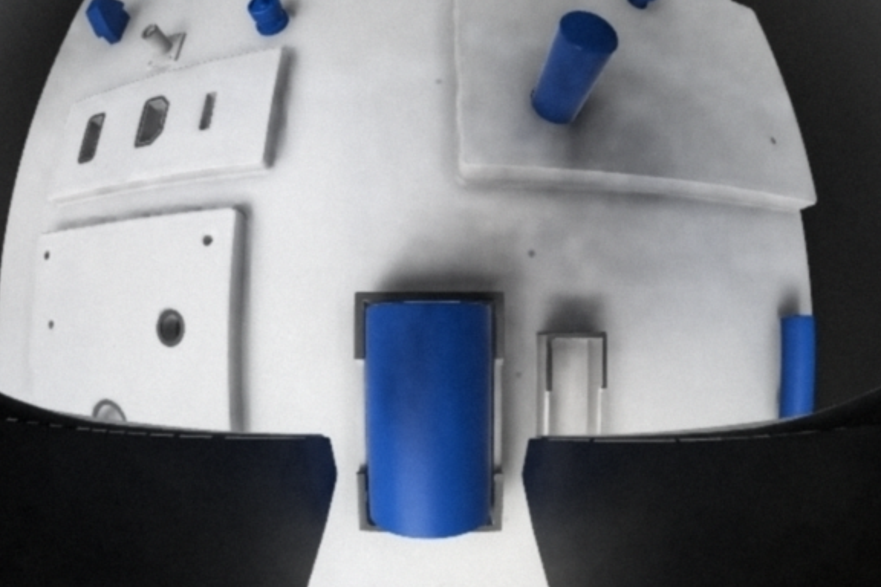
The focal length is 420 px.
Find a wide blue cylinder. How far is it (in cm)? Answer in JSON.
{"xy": [448, 341], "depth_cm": 9.5}
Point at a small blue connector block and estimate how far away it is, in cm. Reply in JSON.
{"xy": [107, 20], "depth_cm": 12.5}
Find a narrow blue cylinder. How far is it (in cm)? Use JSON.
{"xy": [803, 346], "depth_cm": 11.2}
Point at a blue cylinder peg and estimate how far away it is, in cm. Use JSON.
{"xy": [583, 54], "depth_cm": 8.5}
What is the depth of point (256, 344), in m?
0.127
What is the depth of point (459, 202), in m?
0.131
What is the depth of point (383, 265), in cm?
12.9
